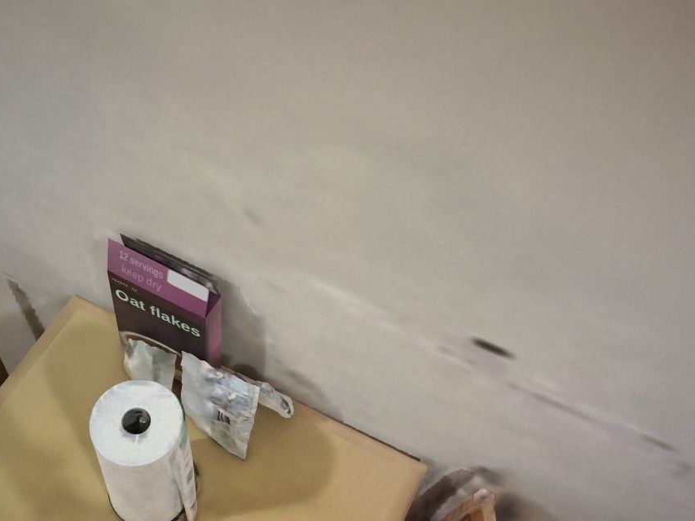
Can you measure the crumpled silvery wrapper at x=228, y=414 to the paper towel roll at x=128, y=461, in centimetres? around 29cm
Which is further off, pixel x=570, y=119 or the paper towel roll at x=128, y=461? the paper towel roll at x=128, y=461
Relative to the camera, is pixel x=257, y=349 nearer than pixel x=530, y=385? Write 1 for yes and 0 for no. 0
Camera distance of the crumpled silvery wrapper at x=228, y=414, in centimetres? around 156cm
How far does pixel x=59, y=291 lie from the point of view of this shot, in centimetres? around 179cm
